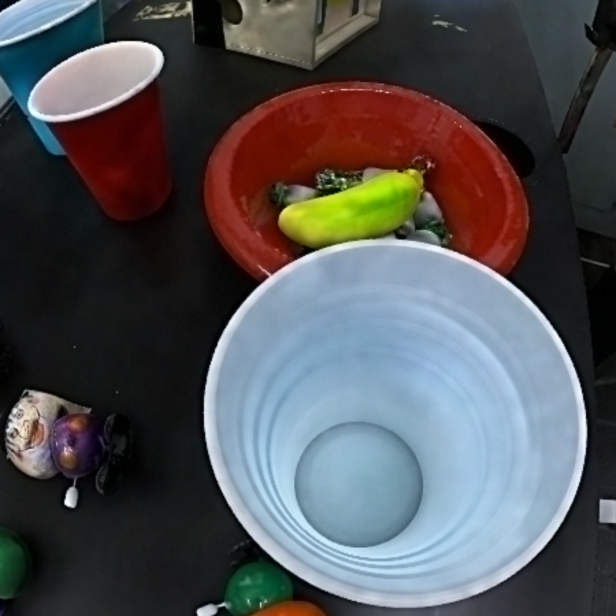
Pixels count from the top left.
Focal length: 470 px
Work out how far the spot at pixel column 596, row 258 is from the camera's viewpoint. Answer in a sentence.

I'd say 1247 mm.

The blue cup at column 319, row 397 and the spot at pixel column 143, row 101: which one is nearer to the camera? Tell me briefly.

Should be the blue cup at column 319, row 397.

Could you estimate how far the spot at pixel column 311, row 303 is from the camera? Tell me briefly.

138 mm from the camera.

Out of the spot at pixel column 282, row 399 and the spot at pixel column 210, row 425, which one is the farther away? Answer in a sentence.

The spot at pixel column 282, row 399 sits farther back.

Need depth of the spot at pixel column 130, row 303 from the camera. Answer in a sentence.

It's about 258 mm away.

the depth at the spot at pixel column 88, row 216? Tell me briefly.

294 mm.

